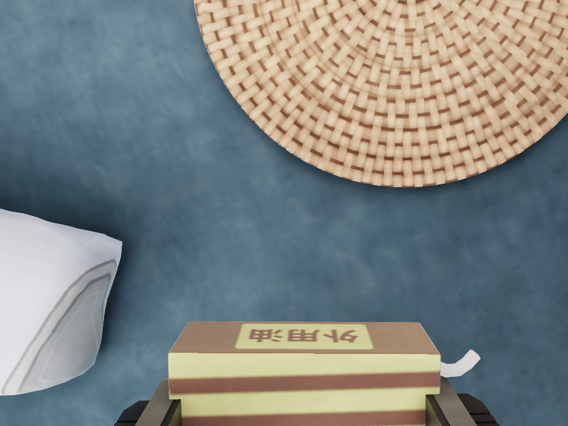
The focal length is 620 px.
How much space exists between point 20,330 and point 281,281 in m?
0.10

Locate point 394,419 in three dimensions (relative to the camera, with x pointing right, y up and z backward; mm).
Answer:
(24, -44, -133)

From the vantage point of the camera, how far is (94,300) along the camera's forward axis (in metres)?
0.22

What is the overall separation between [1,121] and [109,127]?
0.138 feet

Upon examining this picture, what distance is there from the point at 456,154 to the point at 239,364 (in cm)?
13.5

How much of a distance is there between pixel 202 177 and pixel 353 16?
0.273ft

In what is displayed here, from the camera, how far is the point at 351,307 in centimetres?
25.0

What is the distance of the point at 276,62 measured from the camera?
0.23 m

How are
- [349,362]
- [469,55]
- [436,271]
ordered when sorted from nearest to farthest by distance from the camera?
[349,362]
[469,55]
[436,271]

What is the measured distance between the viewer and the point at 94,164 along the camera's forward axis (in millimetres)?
244

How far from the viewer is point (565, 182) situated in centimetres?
23.8

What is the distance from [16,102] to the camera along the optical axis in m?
0.24

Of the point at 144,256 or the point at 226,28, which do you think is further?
the point at 144,256

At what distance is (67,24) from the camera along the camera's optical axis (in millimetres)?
236

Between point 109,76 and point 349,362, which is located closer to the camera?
point 349,362

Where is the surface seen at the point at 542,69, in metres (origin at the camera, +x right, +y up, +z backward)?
(0.095, 0.053, -0.224)

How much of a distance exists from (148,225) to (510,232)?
14.3 centimetres

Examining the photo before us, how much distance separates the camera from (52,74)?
0.786 ft

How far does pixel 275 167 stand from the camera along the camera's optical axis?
24.2cm

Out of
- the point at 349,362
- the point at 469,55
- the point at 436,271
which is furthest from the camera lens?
the point at 436,271

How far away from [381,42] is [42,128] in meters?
0.13

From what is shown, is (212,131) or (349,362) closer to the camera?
(349,362)

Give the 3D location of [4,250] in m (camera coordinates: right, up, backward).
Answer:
(-0.088, -0.012, -0.197)
